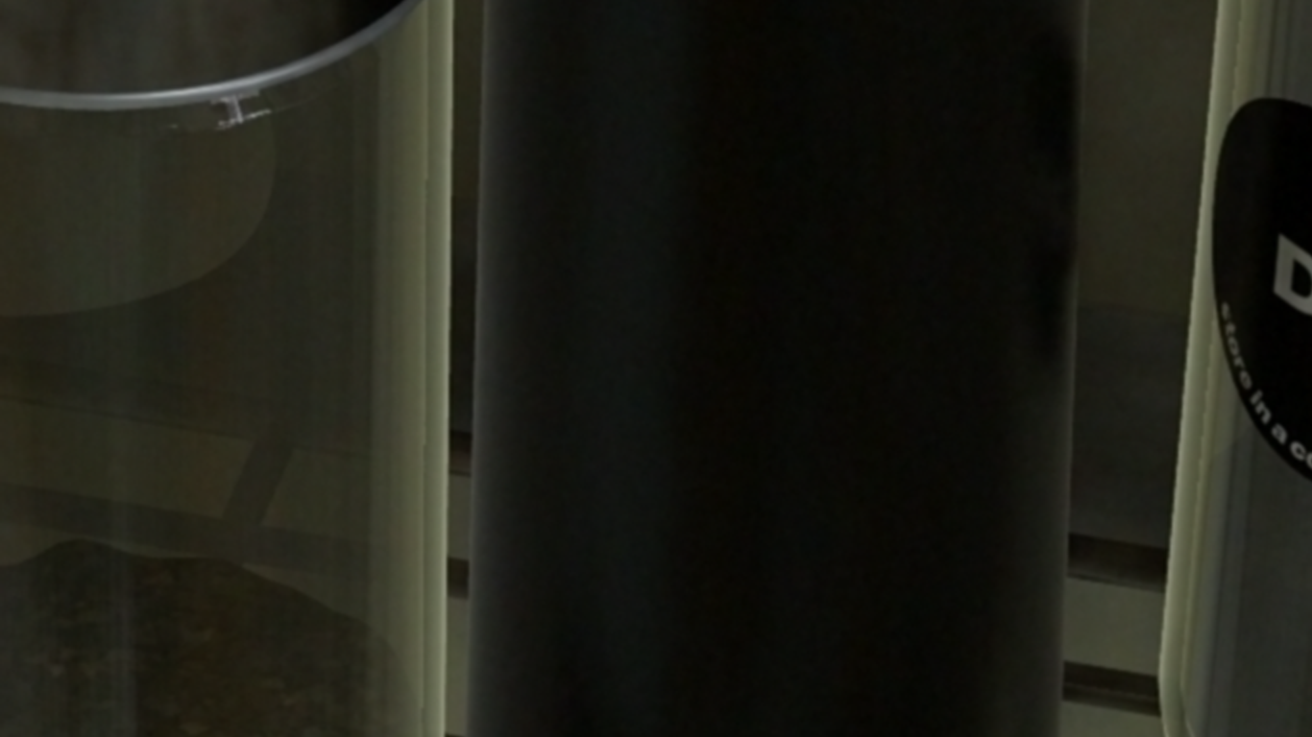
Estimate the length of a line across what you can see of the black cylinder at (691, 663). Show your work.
Physical size ≈ 3.9 cm
Edge pixels: (467, 655), (1063, 677)
Size in the image = sqrt((1063 - 467)^2 + (677 - 655)^2) = 596 px
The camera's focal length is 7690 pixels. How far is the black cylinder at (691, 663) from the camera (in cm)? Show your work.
Distance = focal length * physical size / size in the image = 7690 * 3.9 / 596 = 50.3 cm
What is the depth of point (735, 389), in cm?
47.4
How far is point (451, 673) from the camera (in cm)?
59.2
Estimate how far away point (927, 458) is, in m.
0.481
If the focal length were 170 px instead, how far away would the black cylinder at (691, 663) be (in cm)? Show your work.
Distance = focal length * physical size / size in the image = 170 * 3.9 / 596 = 1.1 cm
